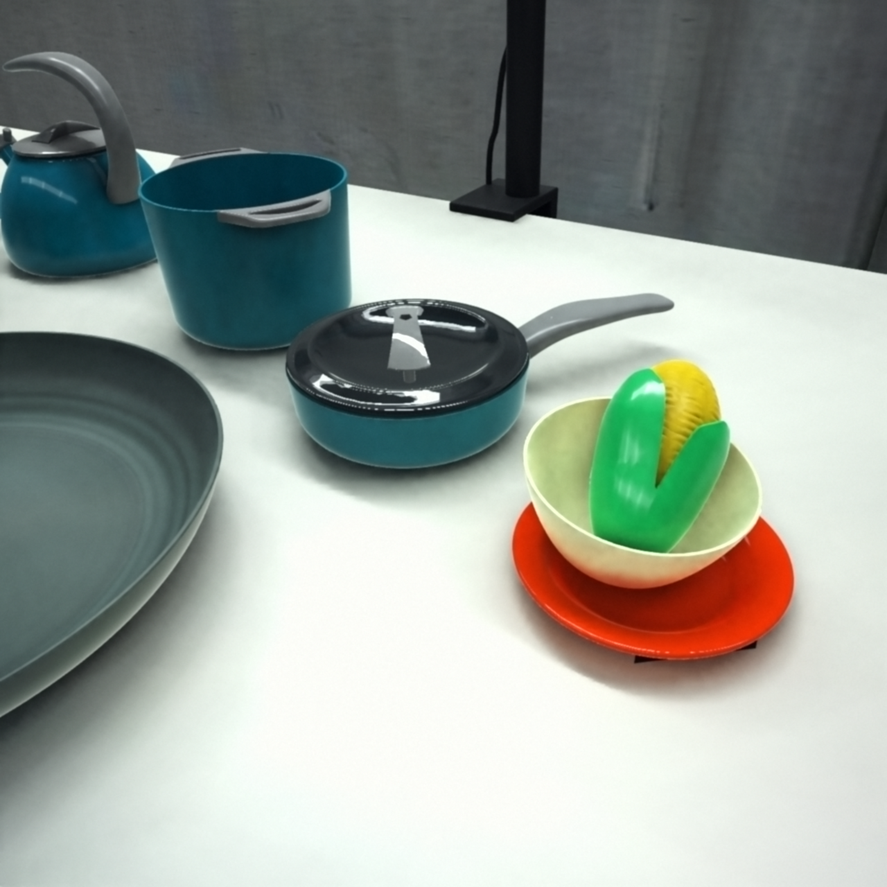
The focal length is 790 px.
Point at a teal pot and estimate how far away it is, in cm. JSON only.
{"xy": [241, 213], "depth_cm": 38.1}
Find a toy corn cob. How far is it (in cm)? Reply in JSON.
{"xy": [634, 470], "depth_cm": 25.4}
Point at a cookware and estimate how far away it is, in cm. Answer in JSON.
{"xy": [452, 349], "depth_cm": 37.3}
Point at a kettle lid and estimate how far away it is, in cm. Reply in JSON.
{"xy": [36, 146], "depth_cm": 52.0}
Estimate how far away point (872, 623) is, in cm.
26.7
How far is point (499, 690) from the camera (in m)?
0.248
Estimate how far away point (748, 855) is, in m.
0.203
